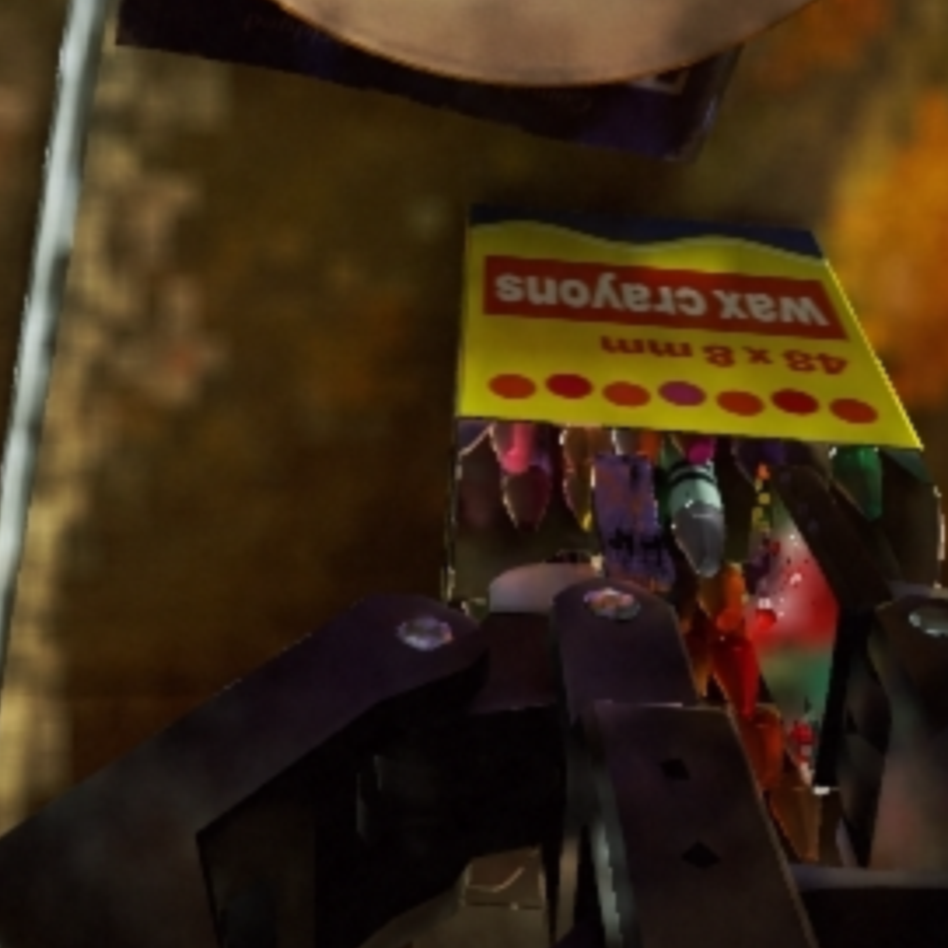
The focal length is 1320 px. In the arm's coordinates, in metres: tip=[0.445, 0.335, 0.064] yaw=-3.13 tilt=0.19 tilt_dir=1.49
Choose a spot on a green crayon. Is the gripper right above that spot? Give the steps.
Green crayon: at (862, 474)
Where the gripper would land: (624, 185)
Error right in the image ≈ 0.031 m
Error up in the image ≈ -0.009 m
Image right, in the arm's axes = (cos(yaw), sin(yaw)) = (cos(-3.13), sin(-3.13)) = (-1.000, -0.012)
Image up, in the arm's axes = (-sin(yaw), cos(yaw)) = (0.012, -1.000)
Move = error right · image right + error up · image up = 0.031 · (-1.000, -0.012) + (-0.009) · (0.012, -1.000) = (-0.031, 0.009) m
Goal = tip + move = (0.445, 0.335) + (-0.031, 0.009) = (0.414, 0.344) m
Distance to move = √((-0.031)² + 0.009²) = 0.032 m
Lined up (within 0.02 m)? 0.032 ≥ 0.02, so no
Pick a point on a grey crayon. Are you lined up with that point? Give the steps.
Grey crayon: at (701, 543)
Where the gripper would land: (624, 185)
Error right in the image ≈ 0.006 m
Error up in the image ≈ -0.016 m
Image right, in the arm's axes = (cos(yaw), sin(yaw)) = (cos(-3.13), sin(-3.13)) = (-1.000, -0.012)
Image up, in the arm's axes = (-sin(yaw), cos(yaw)) = (0.012, -1.000)
Move = error right · image right + error up · image up = 0.006 · (-1.000, -0.012) + (-0.016) · (0.012, -1.000) = (-0.006, 0.016) m
Goal = tip + move = (0.445, 0.335) + (-0.006, 0.016) = (0.439, 0.351) m
Distance to move = √((-0.006)² + 0.016²) = 0.017 m
Lined up (within 0.02 m)? 0.017 < 0.02, so yes
